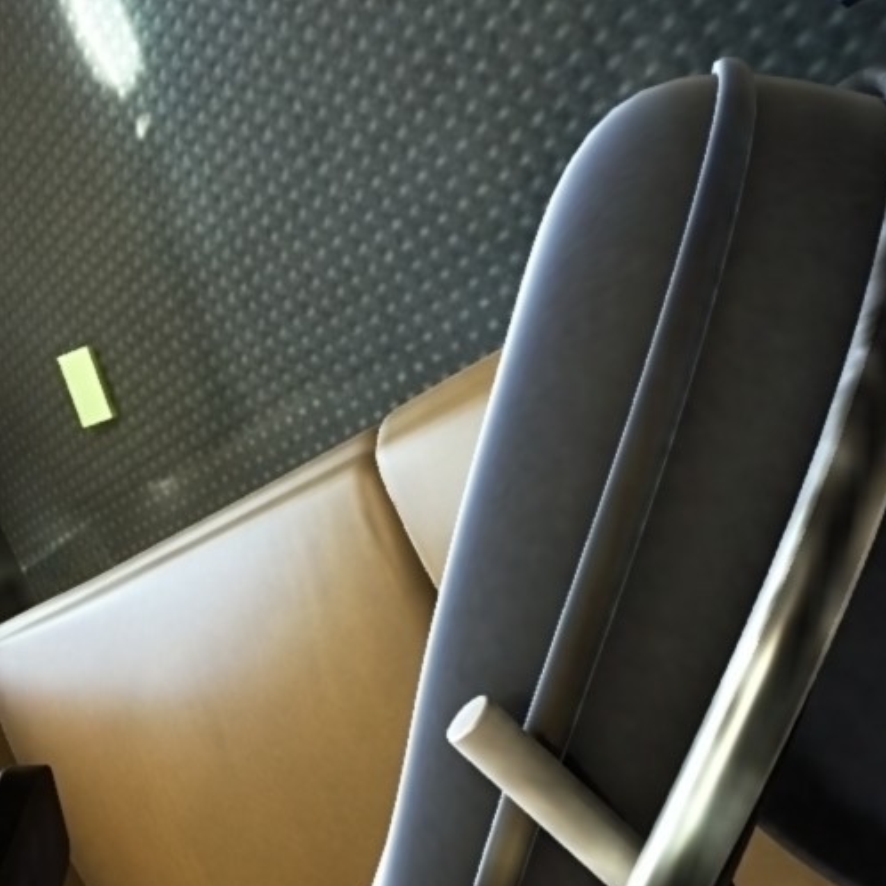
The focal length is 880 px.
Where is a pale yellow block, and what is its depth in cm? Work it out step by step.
Pixel: (82, 383)
Edges: (74, 350), (100, 421)
Span in the image = √((100 − 74)² + (421 − 350)²) = 76 px
Real span ≈ 11.5 cm
Depth = focal length × real span / span in the image = 880 × 11.5 / 76 = 133.2 cm
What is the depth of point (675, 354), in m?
0.102
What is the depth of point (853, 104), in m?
0.133
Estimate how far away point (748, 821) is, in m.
0.095
